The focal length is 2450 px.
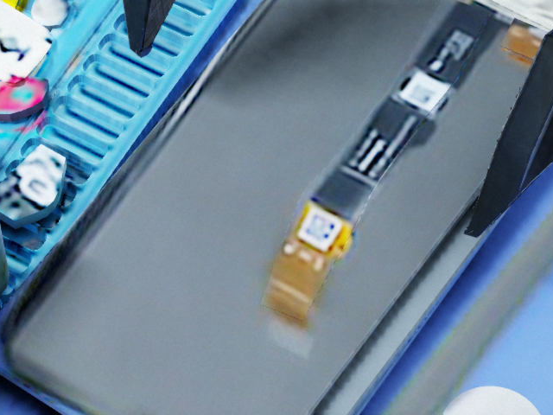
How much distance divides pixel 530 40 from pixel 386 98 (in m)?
0.04

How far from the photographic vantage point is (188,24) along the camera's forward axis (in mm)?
587

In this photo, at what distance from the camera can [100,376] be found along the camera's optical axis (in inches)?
20.76

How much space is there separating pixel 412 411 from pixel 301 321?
3.1cm

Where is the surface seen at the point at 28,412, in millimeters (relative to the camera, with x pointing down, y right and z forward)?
(45, -54, 535)

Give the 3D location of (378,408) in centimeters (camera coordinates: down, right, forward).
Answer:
(4.4, 2.2, 53.6)

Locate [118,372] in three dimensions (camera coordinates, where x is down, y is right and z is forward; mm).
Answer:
(35, -34, 528)

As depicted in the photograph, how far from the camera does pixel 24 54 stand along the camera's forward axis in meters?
0.57

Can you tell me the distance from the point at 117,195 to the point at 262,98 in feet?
0.14

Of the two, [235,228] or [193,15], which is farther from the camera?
[193,15]

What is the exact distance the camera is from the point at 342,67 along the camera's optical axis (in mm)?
569

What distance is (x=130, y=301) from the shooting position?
53.7cm

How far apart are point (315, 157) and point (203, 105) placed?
1.15 inches

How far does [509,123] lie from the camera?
50.2 centimetres

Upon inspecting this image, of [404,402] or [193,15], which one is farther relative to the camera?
[193,15]

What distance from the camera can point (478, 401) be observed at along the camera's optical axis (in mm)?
344

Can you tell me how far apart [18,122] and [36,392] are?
74mm

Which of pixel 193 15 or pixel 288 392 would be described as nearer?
pixel 288 392

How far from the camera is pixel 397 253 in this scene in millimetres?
544

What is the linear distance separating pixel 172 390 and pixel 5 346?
0.124ft

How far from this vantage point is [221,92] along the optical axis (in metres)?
0.56
